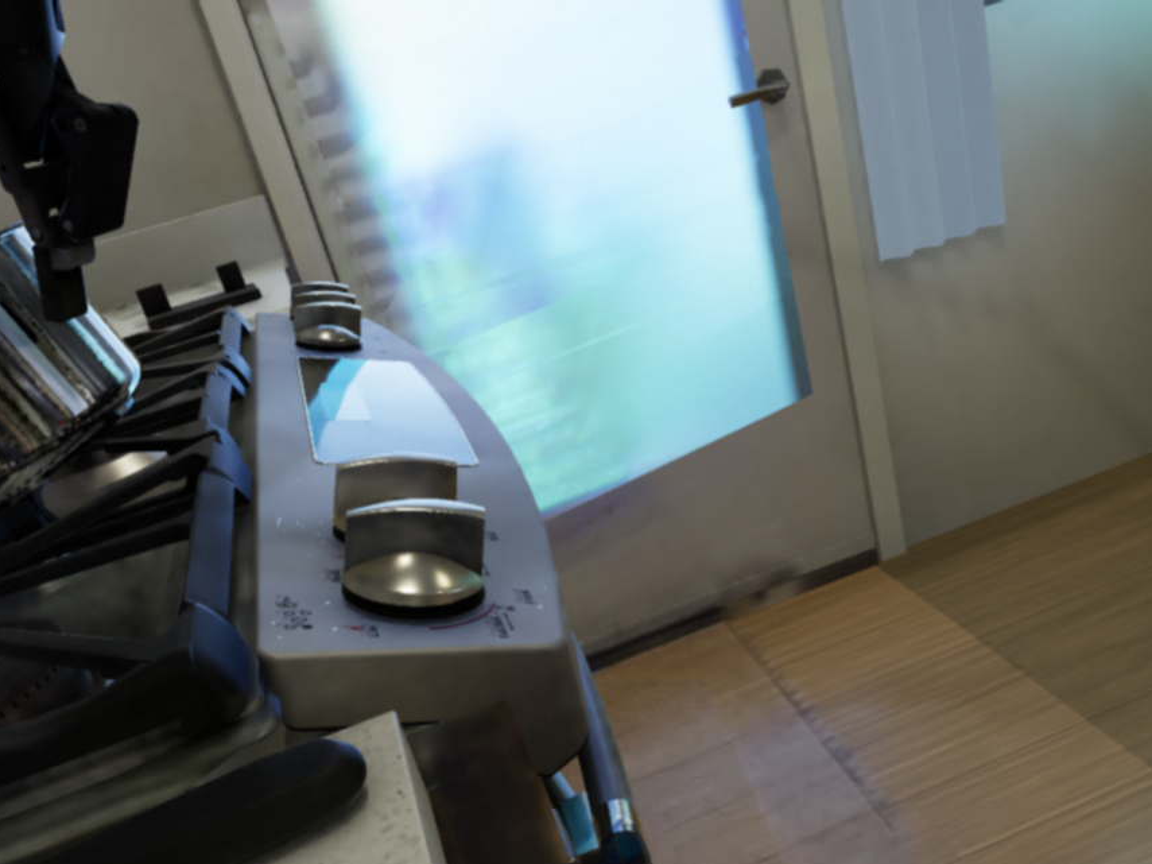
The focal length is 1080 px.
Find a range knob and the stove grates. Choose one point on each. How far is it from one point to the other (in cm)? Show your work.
Range knob: pixel (412, 578), depth ≈ 38.8 cm
Stove grates: pixel (205, 686), depth ≈ 33.9 cm
Difference across the image ≈ 6.5 cm
Depth difference = 38.8 - 33.9 = 4.9 cm
Straight-line distance = √(difference across the image² + depth difference²) = √(6.5² + 4.9²) = 8.1 cm
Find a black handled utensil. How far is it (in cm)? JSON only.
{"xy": [142, 859], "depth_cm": 29.2}
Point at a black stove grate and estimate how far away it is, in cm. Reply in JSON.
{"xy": [227, 321], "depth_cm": 94.7}
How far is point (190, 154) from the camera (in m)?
1.595
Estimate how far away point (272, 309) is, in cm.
124.2
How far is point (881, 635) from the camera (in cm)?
193.8
